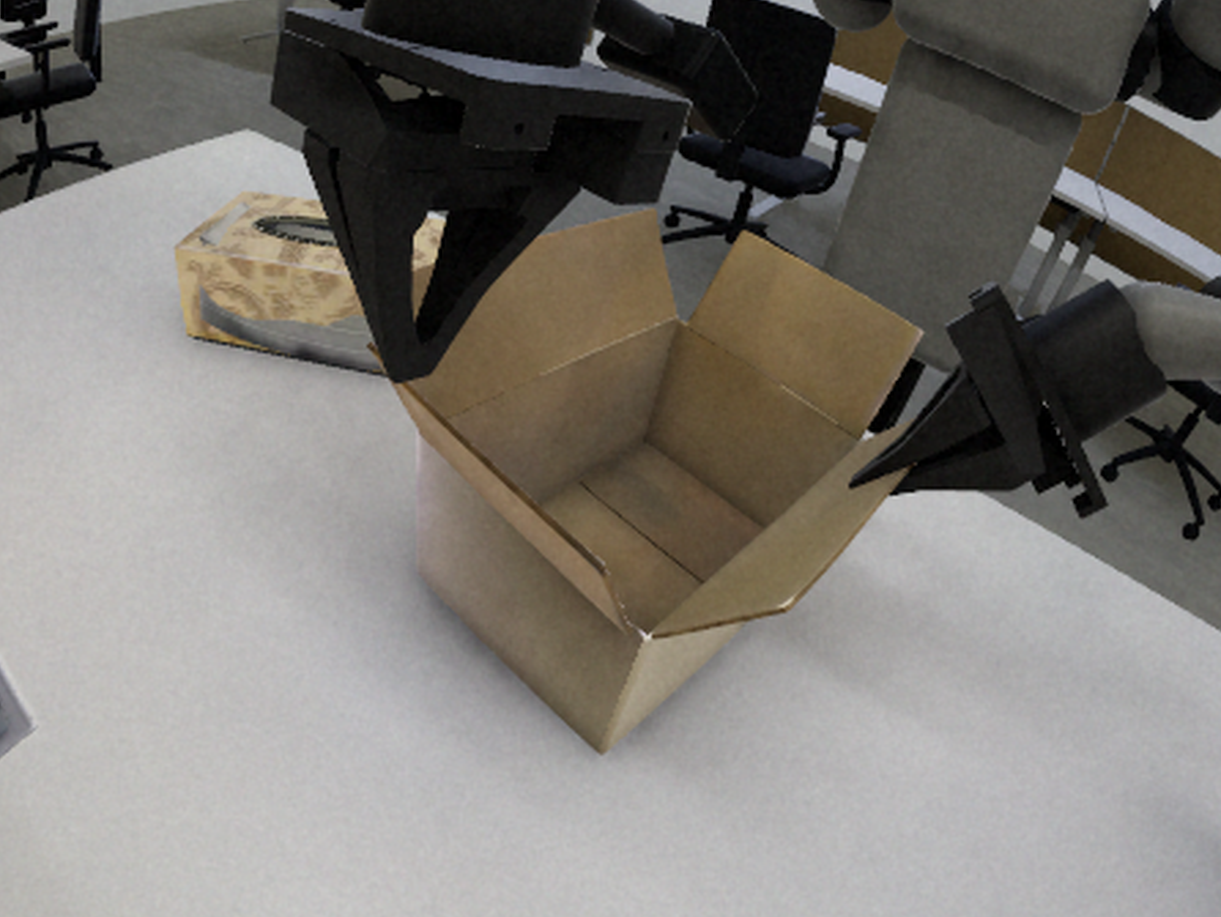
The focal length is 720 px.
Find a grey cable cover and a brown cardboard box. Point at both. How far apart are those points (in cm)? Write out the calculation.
Grey cable cover: pixel (6, 734), depth: about 24.3 cm
Brown cardboard box: pixel (576, 499), depth: about 48.6 cm
Offset in the image plane: about 30.6 cm
Depth offset = 48.6 - 24.3 = 24.3 cm
Distance = sqrt(offset in the image plane^2 + depth offset^2) = sqrt(30.6^2 + 24.3^2) = 39.1 cm
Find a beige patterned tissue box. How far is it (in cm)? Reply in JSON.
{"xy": [266, 277], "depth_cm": 48.8}
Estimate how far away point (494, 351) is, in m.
0.372
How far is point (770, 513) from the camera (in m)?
0.492
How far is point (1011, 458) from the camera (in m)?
0.263
